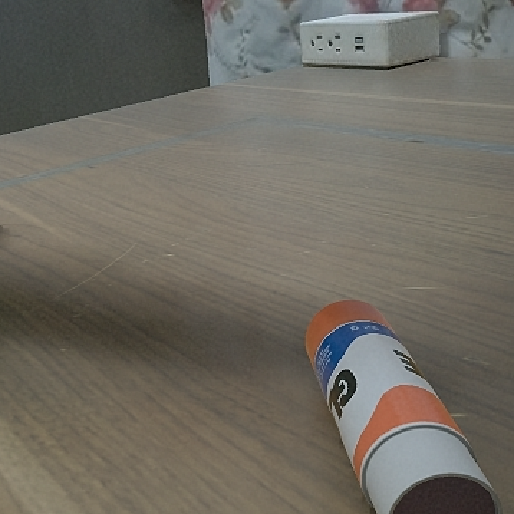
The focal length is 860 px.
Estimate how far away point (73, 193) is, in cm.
57.0
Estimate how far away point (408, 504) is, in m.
0.181
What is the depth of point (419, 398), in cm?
20.7
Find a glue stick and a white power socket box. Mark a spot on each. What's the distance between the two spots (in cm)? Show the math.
Glue stick: at (418, 493), depth ≈ 18.0 cm
White power socket box: at (418, 42), depth ≈ 85.6 cm
Offset across the image ≈ 34.9 cm
Depth offset = 85.6 - 18.0 = 67.6 cm
Total distance = sqrt(offset across the image^2 + depth offset^2) = sqrt(34.9^2 + 67.6^2) = 76.1 cm
